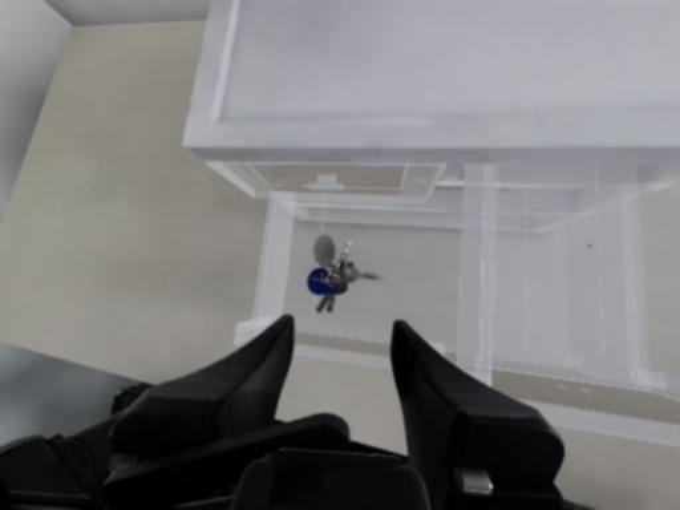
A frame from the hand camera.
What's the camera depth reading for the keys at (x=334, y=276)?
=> ~266 mm
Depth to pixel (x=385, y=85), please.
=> ~146 mm
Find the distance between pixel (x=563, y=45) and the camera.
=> ~132 mm
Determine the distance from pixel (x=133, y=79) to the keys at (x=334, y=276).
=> ~618 mm
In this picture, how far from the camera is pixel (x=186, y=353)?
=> ~391 mm
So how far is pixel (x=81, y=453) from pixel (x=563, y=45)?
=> ~542 mm
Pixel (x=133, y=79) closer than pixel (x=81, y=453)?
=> no
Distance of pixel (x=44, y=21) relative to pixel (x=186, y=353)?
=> ~771 mm
